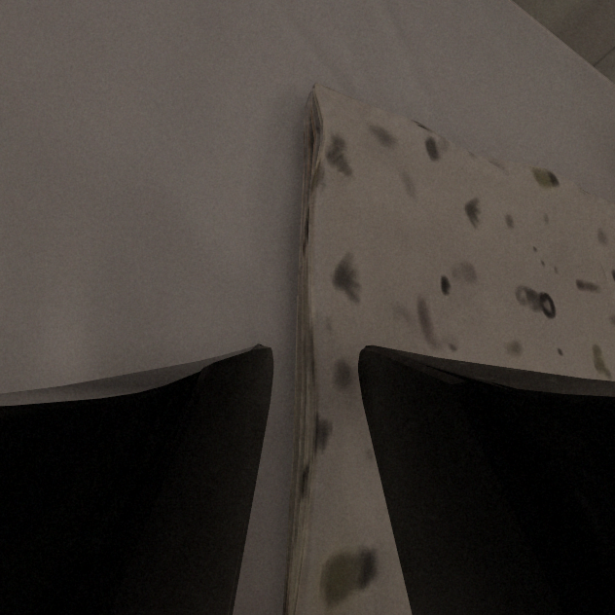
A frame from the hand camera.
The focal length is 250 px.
1. Quick one: depth of the surface at (498, 178)? Answer in a sentence.
It's about 0.177 metres away.
2. Is the surface at (328, 371) nearer the camera than the surface at (387, 235) is?
yes
3. Let me know the depth of the surface at (347, 207). Answer in a sentence.
The surface at (347, 207) sits about 0.119 metres away.
4. Would you say the surface at (342, 102) lies more than 0.07 metres from where the camera is?
yes
